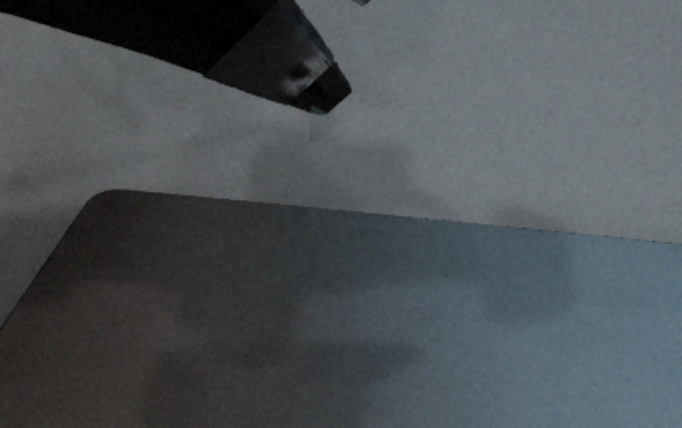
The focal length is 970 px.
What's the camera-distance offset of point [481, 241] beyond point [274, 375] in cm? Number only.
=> 4.0
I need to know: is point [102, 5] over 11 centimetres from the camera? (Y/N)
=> Y
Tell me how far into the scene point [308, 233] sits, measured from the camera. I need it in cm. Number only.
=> 31.3
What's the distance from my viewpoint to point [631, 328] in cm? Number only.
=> 27.3
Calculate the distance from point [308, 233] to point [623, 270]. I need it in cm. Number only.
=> 9.9
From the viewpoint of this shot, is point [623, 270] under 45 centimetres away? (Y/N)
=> Y
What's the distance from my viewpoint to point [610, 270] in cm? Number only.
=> 29.2
